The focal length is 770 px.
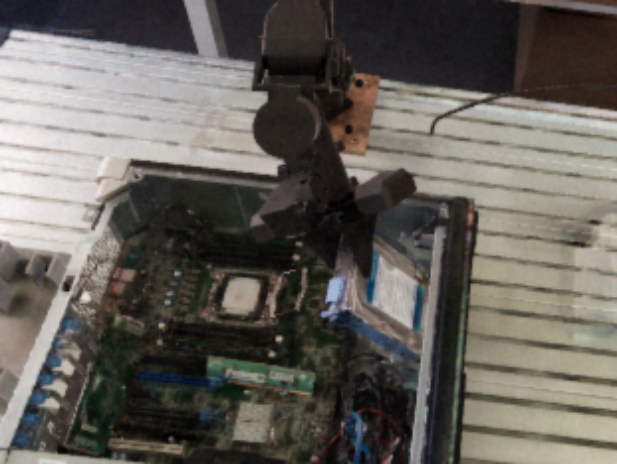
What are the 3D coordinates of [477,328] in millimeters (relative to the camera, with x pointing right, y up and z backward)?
(230, -130, -1048)

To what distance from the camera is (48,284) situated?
3.690ft

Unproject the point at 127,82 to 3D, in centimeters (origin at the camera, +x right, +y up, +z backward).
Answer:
(-28.0, 24.4, -129.3)

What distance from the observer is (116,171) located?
1000mm

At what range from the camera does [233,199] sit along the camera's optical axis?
104.1cm

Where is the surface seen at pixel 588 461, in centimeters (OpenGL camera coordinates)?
(34.9, -28.5, -95.5)

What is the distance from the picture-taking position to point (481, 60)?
2320 mm

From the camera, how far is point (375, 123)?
1.22 meters

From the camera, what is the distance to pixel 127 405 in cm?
101.0

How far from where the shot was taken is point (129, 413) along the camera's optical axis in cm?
101.4

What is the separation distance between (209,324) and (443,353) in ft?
1.11

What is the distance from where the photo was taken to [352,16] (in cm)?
244.1

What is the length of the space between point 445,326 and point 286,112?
31.4cm

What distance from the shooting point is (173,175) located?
994 millimetres
